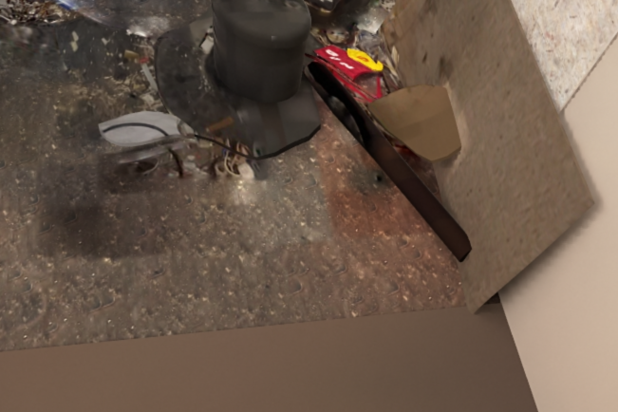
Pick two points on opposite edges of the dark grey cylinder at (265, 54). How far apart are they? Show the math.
Physical size ~ 20.1 cm
Opposite edges: (193, 131), (308, 10)
Apparent size = sqrt((308 - 193)**2 + (131 - 10)**2) = 167 px
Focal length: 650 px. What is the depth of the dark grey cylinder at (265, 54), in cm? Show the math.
Depth = focal length * physical size / apparent size = 650 * 20.1 / 167 = 78.2 cm
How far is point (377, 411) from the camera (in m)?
0.653
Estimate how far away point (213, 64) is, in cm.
85.6
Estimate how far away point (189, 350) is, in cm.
66.9
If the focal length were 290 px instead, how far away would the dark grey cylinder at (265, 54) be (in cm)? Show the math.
Depth = focal length * physical size / apparent size = 290 * 20.1 / 167 = 34.9 cm
